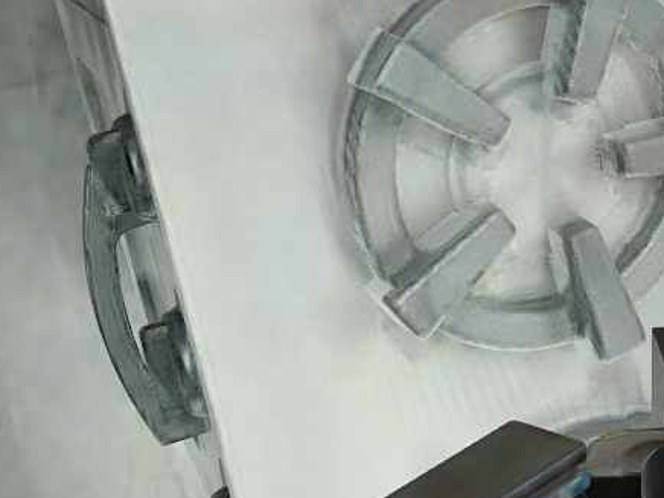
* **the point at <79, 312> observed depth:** 84.1 centimeters
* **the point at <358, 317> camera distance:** 40.6 centimeters
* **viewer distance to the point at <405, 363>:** 41.5 centimeters
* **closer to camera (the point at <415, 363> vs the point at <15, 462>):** the point at <415, 363>
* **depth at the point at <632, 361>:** 44.1 centimeters
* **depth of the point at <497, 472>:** 11.3 centimeters
